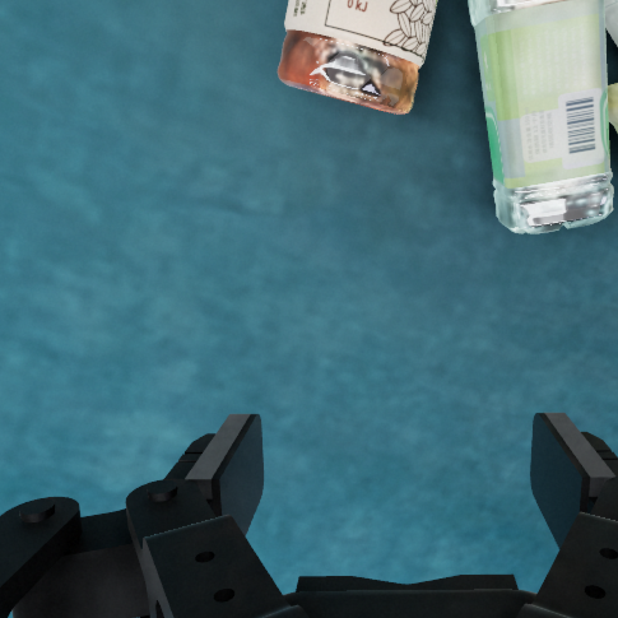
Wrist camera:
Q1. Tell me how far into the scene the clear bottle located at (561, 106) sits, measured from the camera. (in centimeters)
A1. 28.2

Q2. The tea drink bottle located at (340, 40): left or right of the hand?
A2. left

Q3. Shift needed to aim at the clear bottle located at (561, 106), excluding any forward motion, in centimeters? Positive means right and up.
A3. (7.9, 10.0)

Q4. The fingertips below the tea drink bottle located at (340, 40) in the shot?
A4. yes

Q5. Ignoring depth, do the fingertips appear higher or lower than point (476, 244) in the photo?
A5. lower

